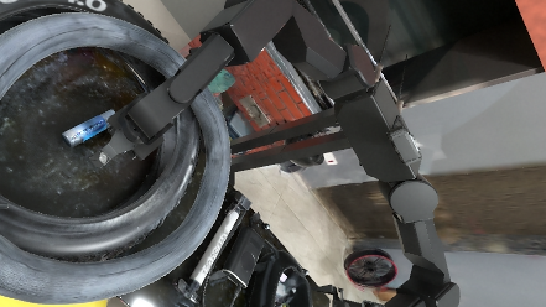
Camera distance of the black electric pump at <239, 271>?
1: 140.1 cm
2: 77.0 cm
Answer:
2
Camera distance of the white hand pump at <197, 277>?
1: 67.0 cm
2: 140.0 cm
3: 292.5 cm
4: 32.1 cm
Answer:
1
Camera distance of pixel <36, 244>?
1: 18.4 cm
2: 37.6 cm
3: 9.0 cm
4: 76.9 cm
Answer:
2
Camera distance of pixel <219, 6>?
1: 405.5 cm
2: 193.3 cm
3: 280.0 cm
Answer:
2
Camera distance of pixel <395, 108>?
1: 91.9 cm
2: 43.0 cm
Answer:
1
Camera distance of the black tool bag at <276, 274>?
1: 42.3 cm
2: 157.9 cm
3: 81.8 cm
Answer:
3
How far into the scene is pixel <61, 68>, counting from the camera?
1: 126.7 cm
2: 52.7 cm
3: 81.7 cm
4: 34.0 cm
Answer:
2
how far pixel <325, 112> from the white hand pump at <197, 277>
1: 71.1 cm
2: 36.0 cm
3: 140.6 cm
Answer:
1
